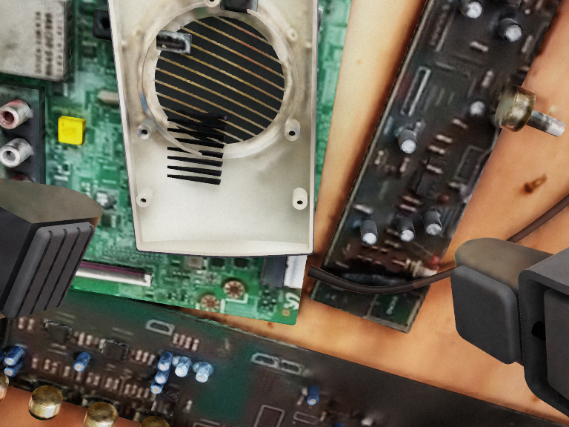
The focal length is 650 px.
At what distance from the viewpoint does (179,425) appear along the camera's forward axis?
32.0 cm

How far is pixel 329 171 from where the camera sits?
26.3 cm

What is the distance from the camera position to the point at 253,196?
25.5cm

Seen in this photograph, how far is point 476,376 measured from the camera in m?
0.301

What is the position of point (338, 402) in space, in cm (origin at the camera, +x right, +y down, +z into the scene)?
(2.6, 9.0, 30.7)

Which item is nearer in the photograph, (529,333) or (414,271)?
(529,333)

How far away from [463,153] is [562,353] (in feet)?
0.431

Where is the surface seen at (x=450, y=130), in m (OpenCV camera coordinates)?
(0.063, -0.032, 0.247)

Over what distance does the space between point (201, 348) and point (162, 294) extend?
0.034 metres

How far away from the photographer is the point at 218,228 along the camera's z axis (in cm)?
26.3

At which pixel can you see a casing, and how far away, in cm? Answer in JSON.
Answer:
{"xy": [245, 57], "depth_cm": 23.1}

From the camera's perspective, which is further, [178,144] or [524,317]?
[178,144]

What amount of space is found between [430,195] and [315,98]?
64 millimetres

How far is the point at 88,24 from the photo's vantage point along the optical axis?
0.239 meters

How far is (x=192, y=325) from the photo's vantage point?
29.4 centimetres

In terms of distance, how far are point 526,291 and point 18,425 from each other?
0.289 metres

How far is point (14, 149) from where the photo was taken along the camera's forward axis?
0.243m

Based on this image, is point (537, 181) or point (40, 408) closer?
point (537, 181)

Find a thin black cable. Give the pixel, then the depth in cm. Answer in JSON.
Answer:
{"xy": [334, 282], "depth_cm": 26.9}
